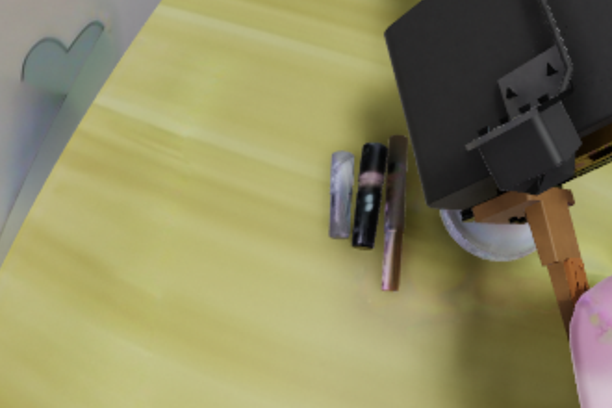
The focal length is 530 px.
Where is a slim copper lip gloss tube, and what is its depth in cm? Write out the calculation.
Position in the image: (392, 208)
Endpoints: (391, 291), (398, 135)
Size in the image = sqrt((398 - 391)^2 + (291 - 135)^2) = 156 px
Physical size ≈ 9.3 cm
Distance = focal length * physical size / size in the image = 530 * 9.3 / 156 = 31.6 cm
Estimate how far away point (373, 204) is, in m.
0.299
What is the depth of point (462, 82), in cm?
20.7
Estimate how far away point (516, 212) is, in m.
0.195
